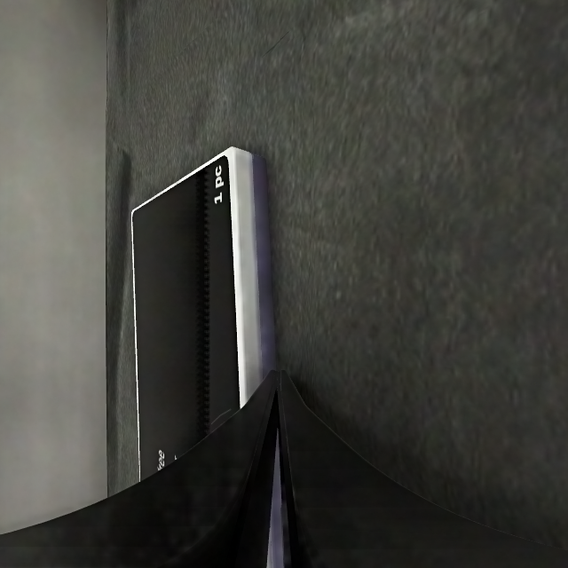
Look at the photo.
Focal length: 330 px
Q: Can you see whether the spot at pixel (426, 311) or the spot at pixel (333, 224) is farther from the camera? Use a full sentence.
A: Ranking the spot at pixel (426, 311) and the spot at pixel (333, 224) by depth, the farther comes out as the spot at pixel (333, 224).
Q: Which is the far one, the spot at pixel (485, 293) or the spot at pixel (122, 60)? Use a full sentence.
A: Between the spot at pixel (485, 293) and the spot at pixel (122, 60), the one lying at greater depth is the spot at pixel (122, 60).
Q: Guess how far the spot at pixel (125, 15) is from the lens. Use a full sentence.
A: From where the picture was taken, the spot at pixel (125, 15) is about 248 mm away.
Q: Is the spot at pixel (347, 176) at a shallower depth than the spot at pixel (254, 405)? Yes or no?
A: No
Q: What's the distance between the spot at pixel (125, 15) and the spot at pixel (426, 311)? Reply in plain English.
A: Straight-line distance, the spot at pixel (125, 15) to the spot at pixel (426, 311): 307 mm.
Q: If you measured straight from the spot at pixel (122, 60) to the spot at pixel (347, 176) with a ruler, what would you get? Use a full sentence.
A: The real-world distance between the spot at pixel (122, 60) and the spot at pixel (347, 176) is approximately 243 mm.
